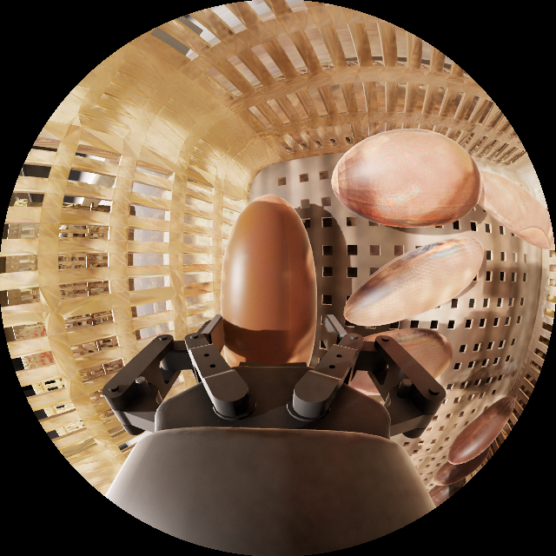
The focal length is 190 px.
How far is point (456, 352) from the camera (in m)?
0.11
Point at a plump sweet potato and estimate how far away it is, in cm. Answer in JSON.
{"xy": [402, 175], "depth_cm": 7.8}
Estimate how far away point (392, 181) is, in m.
0.08
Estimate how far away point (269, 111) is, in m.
0.09
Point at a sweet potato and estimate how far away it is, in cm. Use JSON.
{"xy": [255, 315], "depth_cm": 12.1}
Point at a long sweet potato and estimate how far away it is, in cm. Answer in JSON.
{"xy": [449, 258], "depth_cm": 8.2}
